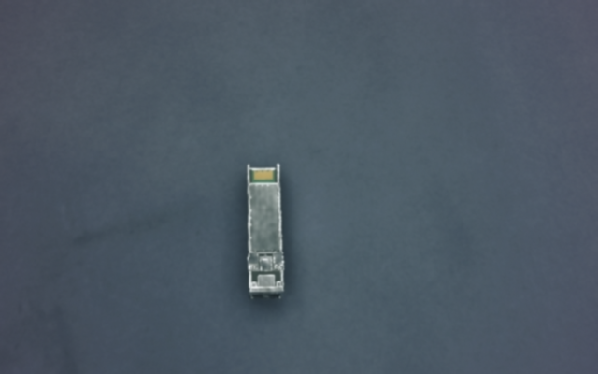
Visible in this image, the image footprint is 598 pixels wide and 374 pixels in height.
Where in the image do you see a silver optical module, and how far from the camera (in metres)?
(263, 237), 0.253 metres

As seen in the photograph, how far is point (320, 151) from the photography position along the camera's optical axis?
282 millimetres

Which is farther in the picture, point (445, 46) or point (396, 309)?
point (445, 46)

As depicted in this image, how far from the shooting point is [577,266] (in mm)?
267

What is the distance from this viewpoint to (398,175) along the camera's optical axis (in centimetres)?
28.0

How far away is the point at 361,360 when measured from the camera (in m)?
0.24

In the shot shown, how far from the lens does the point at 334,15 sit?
0.32 m

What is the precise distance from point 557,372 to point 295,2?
0.681ft

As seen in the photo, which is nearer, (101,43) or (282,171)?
(282,171)

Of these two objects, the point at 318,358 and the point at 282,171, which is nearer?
the point at 318,358

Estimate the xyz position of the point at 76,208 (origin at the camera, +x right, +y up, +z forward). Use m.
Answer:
(-0.092, -0.009, 0.261)

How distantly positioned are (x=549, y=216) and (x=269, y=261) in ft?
0.41

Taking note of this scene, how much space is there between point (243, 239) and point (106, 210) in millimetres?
58

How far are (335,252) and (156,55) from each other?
12.7 cm

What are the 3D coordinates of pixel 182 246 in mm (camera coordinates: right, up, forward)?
(-48, -24, 258)

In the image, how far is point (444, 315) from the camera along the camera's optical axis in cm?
25.4

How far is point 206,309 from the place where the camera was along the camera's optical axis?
0.811 ft

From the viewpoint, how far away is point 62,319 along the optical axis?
0.792 feet
